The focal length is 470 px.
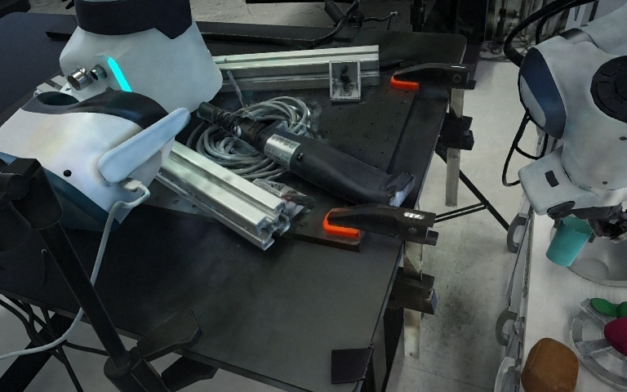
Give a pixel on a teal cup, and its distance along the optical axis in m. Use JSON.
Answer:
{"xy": [564, 246], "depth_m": 0.723}

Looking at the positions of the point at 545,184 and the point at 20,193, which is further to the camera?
the point at 545,184

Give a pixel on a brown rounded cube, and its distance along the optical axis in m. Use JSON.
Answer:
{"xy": [558, 369], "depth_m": 0.586}

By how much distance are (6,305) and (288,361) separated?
0.316 metres

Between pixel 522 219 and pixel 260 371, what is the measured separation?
81.3 cm

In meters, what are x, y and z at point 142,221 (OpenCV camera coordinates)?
(-0.190, 0.029, 0.521)

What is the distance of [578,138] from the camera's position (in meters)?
0.485

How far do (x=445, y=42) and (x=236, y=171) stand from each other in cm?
40.9

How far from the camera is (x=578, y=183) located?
0.541 m

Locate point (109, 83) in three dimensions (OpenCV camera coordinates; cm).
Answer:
(-23.8, -13.1, 54.9)

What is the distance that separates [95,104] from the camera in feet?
1.296

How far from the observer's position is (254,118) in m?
0.596

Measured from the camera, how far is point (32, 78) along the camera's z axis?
0.811m

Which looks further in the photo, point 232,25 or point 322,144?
point 232,25

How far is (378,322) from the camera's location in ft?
1.313

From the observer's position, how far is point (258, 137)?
52.2 cm

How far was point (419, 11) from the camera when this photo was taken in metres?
0.946

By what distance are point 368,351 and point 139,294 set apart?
0.225 metres

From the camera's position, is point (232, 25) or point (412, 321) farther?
point (232, 25)
